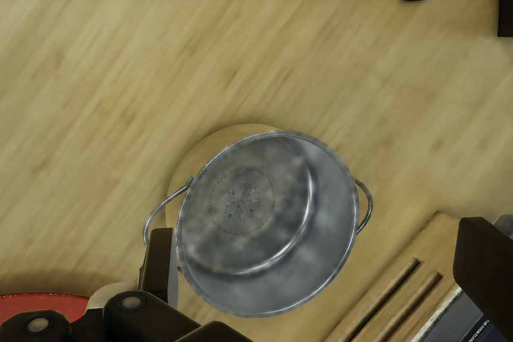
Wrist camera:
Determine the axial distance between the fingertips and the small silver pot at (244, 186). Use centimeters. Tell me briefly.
That'd be 18.4 cm.
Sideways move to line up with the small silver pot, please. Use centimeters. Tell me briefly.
0.6 cm to the left, more or less.
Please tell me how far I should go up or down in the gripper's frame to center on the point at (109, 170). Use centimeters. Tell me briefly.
Move 3.4 cm down.
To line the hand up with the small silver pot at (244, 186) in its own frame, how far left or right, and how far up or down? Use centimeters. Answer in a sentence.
It's 0.6 cm to the left and 5.6 cm down in the gripper's frame.
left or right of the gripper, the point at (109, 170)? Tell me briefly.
The answer is left.
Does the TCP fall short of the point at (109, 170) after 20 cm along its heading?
No.
